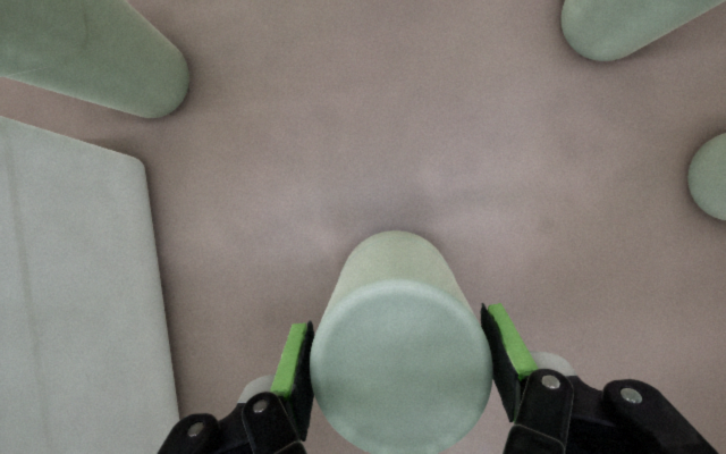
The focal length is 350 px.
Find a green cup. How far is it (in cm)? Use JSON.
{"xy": [420, 368], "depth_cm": 12.7}
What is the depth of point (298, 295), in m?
0.29
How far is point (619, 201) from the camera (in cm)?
27.1
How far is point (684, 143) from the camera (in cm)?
26.6
